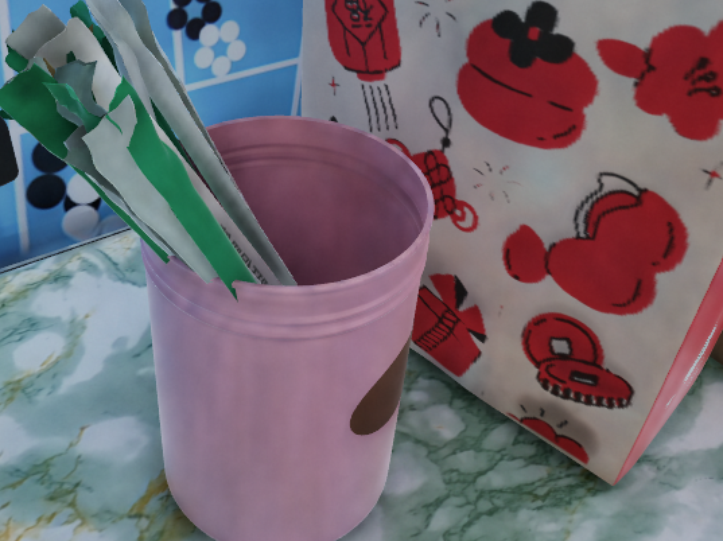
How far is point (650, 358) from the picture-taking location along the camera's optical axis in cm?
31.7

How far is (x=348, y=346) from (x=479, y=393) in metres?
0.16

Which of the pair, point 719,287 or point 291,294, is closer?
point 291,294

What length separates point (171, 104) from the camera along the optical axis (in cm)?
25.7

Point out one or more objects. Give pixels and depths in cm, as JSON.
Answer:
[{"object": "green wrapped straw", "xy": [189, 203], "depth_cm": 20.0}]

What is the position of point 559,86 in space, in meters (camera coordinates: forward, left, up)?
(0.275, -0.072, 0.067)

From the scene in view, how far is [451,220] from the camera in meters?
0.35

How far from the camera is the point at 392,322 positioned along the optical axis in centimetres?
25.9

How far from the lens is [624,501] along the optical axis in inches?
14.37

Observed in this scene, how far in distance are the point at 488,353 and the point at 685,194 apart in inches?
5.44

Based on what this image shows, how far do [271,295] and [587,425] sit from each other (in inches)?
7.79

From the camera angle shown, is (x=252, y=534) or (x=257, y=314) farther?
(x=252, y=534)

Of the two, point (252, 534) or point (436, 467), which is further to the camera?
point (436, 467)

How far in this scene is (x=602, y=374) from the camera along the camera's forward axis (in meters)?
0.34

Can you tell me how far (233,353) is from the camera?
24.4 cm

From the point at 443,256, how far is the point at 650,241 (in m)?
0.11

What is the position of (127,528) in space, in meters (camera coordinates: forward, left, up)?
(0.328, 0.103, -0.113)

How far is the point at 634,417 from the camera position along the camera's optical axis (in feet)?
1.11
